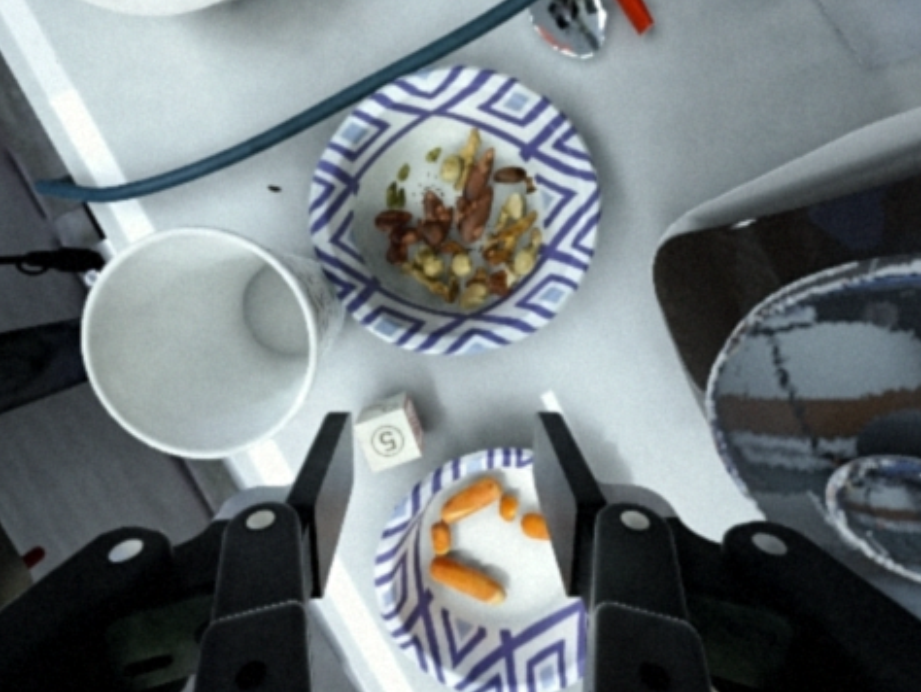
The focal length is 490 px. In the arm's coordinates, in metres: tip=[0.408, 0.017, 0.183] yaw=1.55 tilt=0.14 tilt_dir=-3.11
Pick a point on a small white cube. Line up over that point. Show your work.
Small white cube: at (395, 422)
Where the gripper would land: (443, 342)
Error right in the picture ≈ -0.027 m
Error up in the picture ≈ -0.048 m
Picture right, in the arm's axes = (cos(yaw), sin(yaw)) = (cos(1.55), sin(1.55)) = (0.021, 1.000)
Picture up, in the arm's axes = (-sin(yaw), cos(yaw)) = (-1.000, 0.021)
Move = error right × picture right + error up × picture up = -0.027 × (0.021, 1.000) + (-0.048) × (-1.000, 0.021) = (0.047, -0.028) m
Target = tip + move = (0.408, 0.017) + (0.047, -0.028) = (0.455, -0.011) m
Length of the move = √(0.047² + (-0.028)²) = 0.055 m
Lined up before the move (within 0.02 m)? 0.055 ≥ 0.02, so no
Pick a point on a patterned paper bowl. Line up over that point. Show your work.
Patterned paper bowl: at (432, 125)
Where the gripper would land: (443, 342)
Error right in the picture ≈ -0.007 m
Error up in the picture ≈ 0.119 m
Picture right, in the arm's axes = (cos(yaw), sin(yaw)) = (cos(1.55), sin(1.55)) = (0.021, 1.000)
Picture up, in the arm's axes = (-sin(yaw), cos(yaw)) = (-1.000, 0.021)
Move = error right × picture right + error up × picture up = -0.007 × (0.021, 1.000) + 0.119 × (-1.000, 0.021) = (-0.119, -0.005) m
Target = tip + move = (0.408, 0.017) + (-0.119, -0.005) = (0.289, 0.012) m
Length of the move = √((-0.119)² + (-0.005)²) = 0.119 m
Lined up before the move (within 0.02 m)? 0.119 ≥ 0.02, so no
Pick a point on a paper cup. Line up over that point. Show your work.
Paper cup: at (234, 333)
Where the gripper would land: (443, 342)
Error right in the picture ≈ -0.119 m
Error up in the picture ≈ 0.002 m
Picture right, in the arm's axes = (cos(yaw), sin(yaw)) = (cos(1.55), sin(1.55)) = (0.021, 1.000)
Picture up, in the arm's axes = (-sin(yaw), cos(yaw)) = (-1.000, 0.021)
Move = error right × picture right + error up × picture up = -0.119 × (0.021, 1.000) + 0.002 × (-1.000, 0.021) = (-0.004, -0.119) m
Target = tip + move = (0.408, 0.017) + (-0.004, -0.119) = (0.404, -0.102) m
Length of the move = √((-0.004)² + (-0.119)²) = 0.119 m
Lined up before the move (within 0.02 m)? 0.119 ≥ 0.02, so no
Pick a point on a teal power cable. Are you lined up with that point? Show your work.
Teal power cable: at (511, 6)
Where the gripper would land: (443, 342)
Error right in the picture ≈ 0.032 m
Error up in the picture ≈ 0.163 m
Picture right, in the arm's axes = (cos(yaw), sin(yaw)) = (cos(1.55), sin(1.55)) = (0.021, 1.000)
Picture up, in the arm's axes = (-sin(yaw), cos(yaw)) = (-1.000, 0.021)
Move = error right × picture right + error up × picture up = 0.032 × (0.021, 1.000) + 0.163 × (-1.000, 0.021) = (-0.162, 0.035) m
Target = tip + move = (0.408, 0.017) + (-0.162, 0.035) = (0.246, 0.052) m
Length of the move = √((-0.162)² + 0.035²) = 0.166 m
Lined up (within 0.02 m)? 0.166 ≥ 0.02, so no
